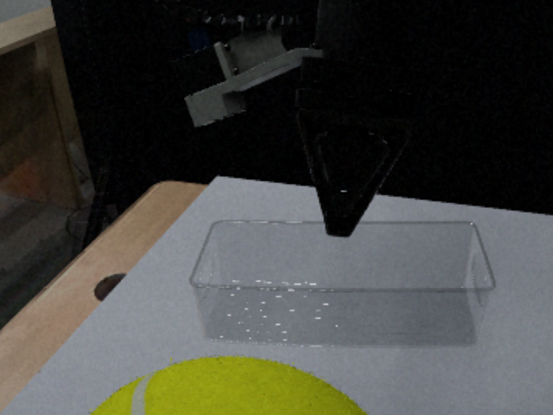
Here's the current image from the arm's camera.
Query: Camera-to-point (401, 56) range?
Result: 0.9 ft
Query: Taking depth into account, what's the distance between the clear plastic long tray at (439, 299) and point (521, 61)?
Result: 4.3 ft
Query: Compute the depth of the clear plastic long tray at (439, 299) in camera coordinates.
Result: 1.3 ft
